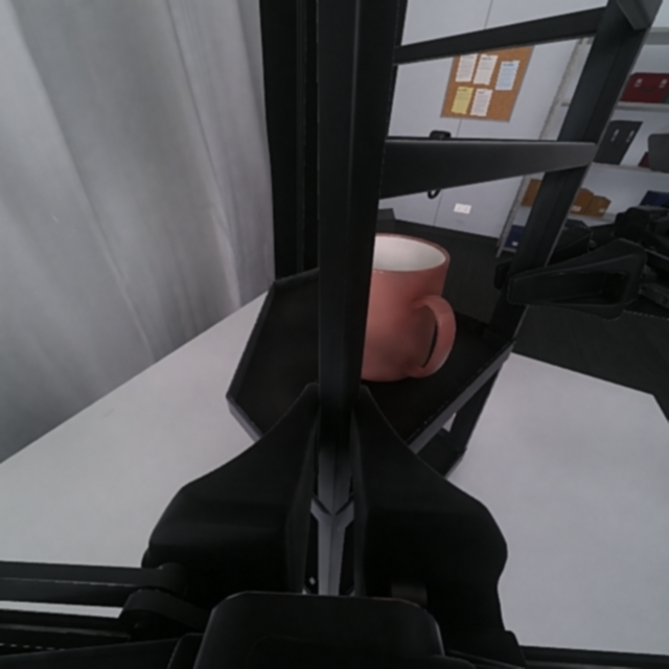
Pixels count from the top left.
(1) Range to the spot at (416,610)? (Unit: mm)
Solution: About 27 millimeters from the camera.
(2) Camera-wise, the spot at (580,635) or the spot at (412,299), which is closer?
Solution: the spot at (412,299)
(3) What distance is there between the spot at (416,610) and the spot at (412,299)? (Unit: mm)
Solution: Estimated: 168 millimeters.
(4) The spot at (377,498) — depth? (Unit: mm)
Solution: I'd say 55 millimeters.
